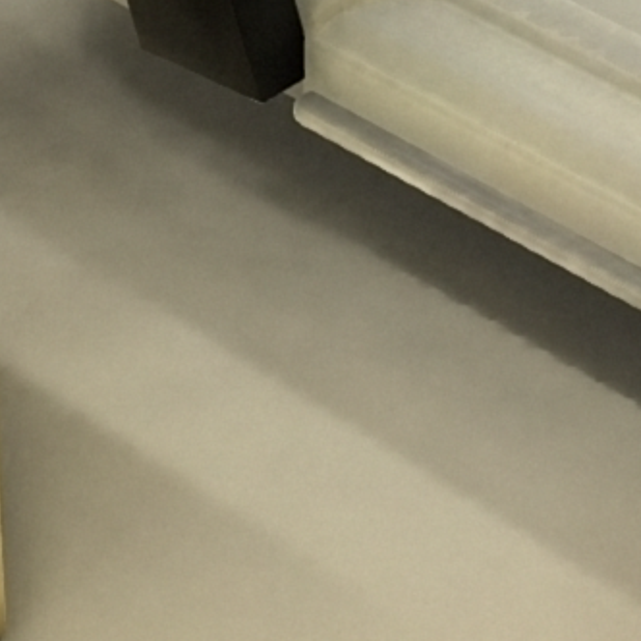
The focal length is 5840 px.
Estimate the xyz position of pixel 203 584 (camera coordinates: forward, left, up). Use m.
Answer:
(0.571, 0.011, -0.026)

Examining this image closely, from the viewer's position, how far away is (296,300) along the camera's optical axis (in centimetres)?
61.9

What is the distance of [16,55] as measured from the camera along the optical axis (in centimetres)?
67.0

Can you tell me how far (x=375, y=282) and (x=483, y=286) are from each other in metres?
0.012

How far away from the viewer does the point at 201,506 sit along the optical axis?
1.914 feet

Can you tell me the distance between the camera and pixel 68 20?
0.677 metres

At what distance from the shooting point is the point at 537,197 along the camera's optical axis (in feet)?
1.932

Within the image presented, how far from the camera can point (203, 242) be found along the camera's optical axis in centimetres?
63.0

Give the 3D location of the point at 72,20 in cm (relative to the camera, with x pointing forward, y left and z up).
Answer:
(67.7, 2.9, 3.5)

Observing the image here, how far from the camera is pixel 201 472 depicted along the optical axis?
1.933 ft

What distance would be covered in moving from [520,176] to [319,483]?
0.037 meters

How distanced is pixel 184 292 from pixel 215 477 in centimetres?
3.8

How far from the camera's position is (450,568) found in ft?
1.878

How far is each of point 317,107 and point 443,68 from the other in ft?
0.053

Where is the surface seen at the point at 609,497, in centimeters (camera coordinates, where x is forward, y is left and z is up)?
(58.3, -2.9, -1.8)

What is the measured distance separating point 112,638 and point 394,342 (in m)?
0.062

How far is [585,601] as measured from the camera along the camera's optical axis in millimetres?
567
